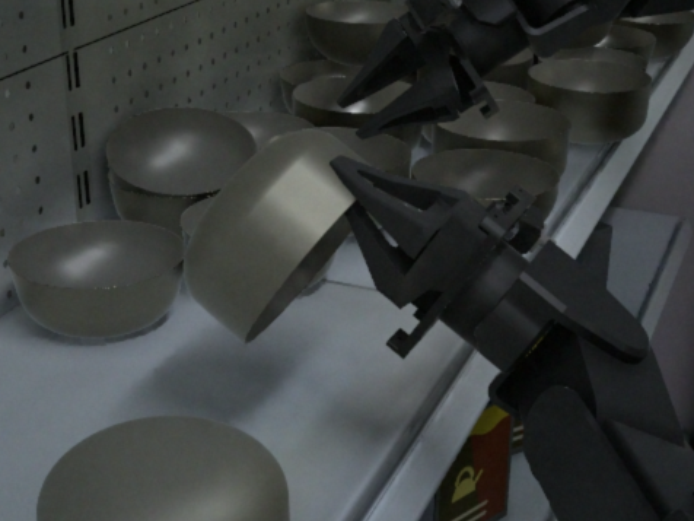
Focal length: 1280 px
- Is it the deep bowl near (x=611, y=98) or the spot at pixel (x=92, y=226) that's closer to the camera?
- The spot at pixel (x=92, y=226).
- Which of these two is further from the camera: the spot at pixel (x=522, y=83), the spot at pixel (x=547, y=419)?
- The spot at pixel (x=522, y=83).
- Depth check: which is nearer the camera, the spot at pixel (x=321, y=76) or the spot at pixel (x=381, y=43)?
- The spot at pixel (x=381, y=43).
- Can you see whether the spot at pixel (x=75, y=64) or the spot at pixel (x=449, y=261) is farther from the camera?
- The spot at pixel (x=75, y=64).
